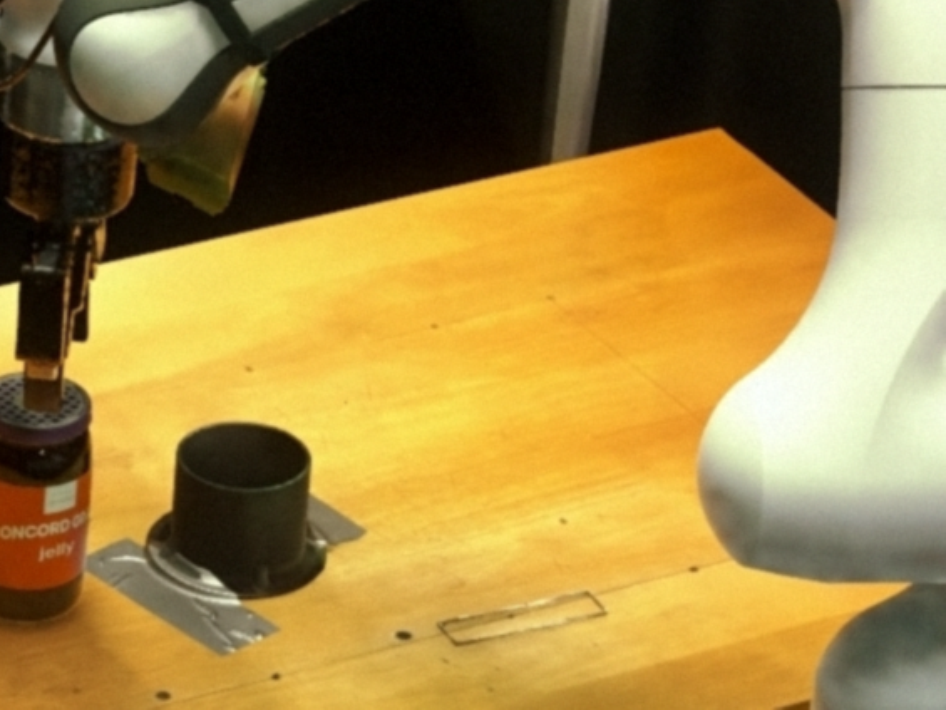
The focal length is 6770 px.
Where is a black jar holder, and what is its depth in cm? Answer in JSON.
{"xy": [278, 540], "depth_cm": 394.9}
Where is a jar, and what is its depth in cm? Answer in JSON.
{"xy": [10, 545], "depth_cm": 388.0}
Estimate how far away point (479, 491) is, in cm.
407.0
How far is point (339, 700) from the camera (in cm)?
386.0
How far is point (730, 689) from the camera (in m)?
3.897
